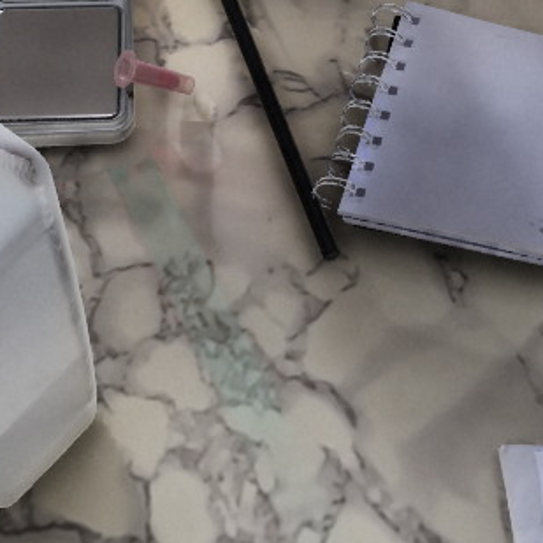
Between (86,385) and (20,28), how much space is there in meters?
0.174

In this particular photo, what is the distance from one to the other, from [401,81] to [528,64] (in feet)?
0.176

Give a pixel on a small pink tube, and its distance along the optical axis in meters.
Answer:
(187, 83), 0.527 meters

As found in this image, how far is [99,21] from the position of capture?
0.531 meters

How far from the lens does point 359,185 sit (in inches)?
19.57

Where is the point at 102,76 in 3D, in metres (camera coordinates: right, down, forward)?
(-0.069, -0.079, 0.518)

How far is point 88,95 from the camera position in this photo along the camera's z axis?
1.683ft

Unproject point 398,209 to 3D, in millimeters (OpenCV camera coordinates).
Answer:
(48, -24, 491)

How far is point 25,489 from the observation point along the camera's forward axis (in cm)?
44.2

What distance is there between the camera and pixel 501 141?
508mm

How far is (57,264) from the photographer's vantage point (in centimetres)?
35.6

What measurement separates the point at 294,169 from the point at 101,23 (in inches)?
4.10

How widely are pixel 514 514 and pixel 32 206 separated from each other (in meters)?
0.217

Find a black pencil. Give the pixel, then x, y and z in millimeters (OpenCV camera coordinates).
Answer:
(304, 190), at (13, -32, 505)

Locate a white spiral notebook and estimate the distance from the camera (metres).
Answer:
(499, 95), 0.519 metres

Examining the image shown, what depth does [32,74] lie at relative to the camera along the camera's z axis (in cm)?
51.7

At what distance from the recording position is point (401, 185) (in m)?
0.497
